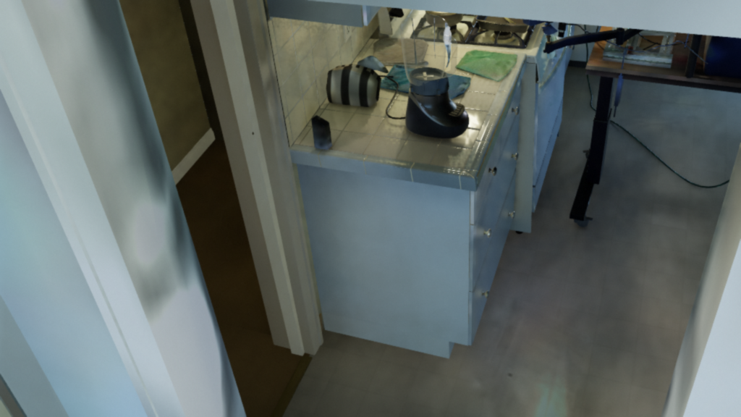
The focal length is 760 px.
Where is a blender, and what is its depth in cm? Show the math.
Location: (425, 116)
Edges: (406, 112), (468, 117)
Apparent span = √((468 - 406)² + (117 - 112)²) = 62 px
Physical span ≈ 20.4 cm
Depth = focal length · physical span / apparent span = 760 · 20.4 / 62 = 250.1 cm
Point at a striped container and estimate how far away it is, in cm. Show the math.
Location: (360, 77)
Edges: (327, 77), (380, 82)
Apparent span = √((380 - 327)² + (82 - 77)²) = 53 px
Physical span ≈ 18.1 cm
Depth = focal length · physical span / apparent span = 760 · 18.1 / 53 = 259.5 cm
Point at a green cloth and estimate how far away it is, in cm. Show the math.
Location: (489, 60)
Edges: (458, 62), (512, 68)
Apparent span = √((512 - 458)² + (68 - 62)²) = 54 px
Physical span ≈ 19.7 cm
Depth = focal length · physical span / apparent span = 760 · 19.7 / 54 = 277.3 cm
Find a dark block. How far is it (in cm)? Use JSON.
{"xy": [319, 127], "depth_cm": 239.5}
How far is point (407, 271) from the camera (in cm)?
268.1
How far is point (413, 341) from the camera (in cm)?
291.9
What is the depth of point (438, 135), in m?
2.428
